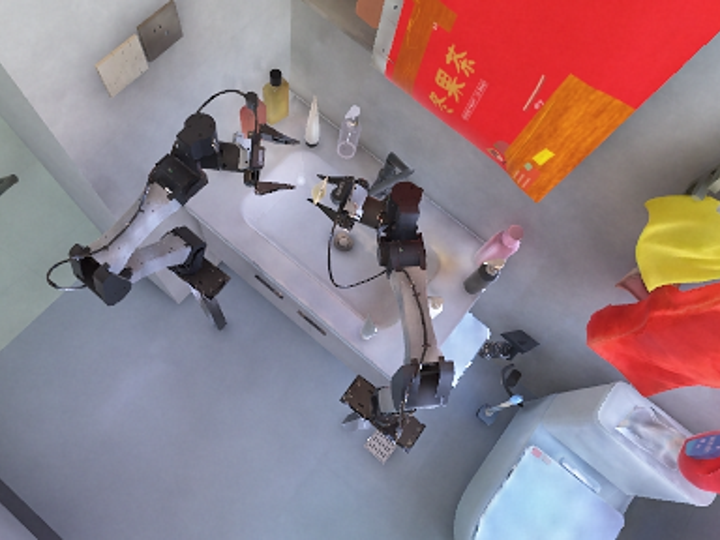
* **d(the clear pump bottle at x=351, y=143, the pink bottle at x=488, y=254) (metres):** 0.47
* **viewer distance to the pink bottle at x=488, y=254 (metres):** 1.44
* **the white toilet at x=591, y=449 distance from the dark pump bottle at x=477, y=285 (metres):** 0.69
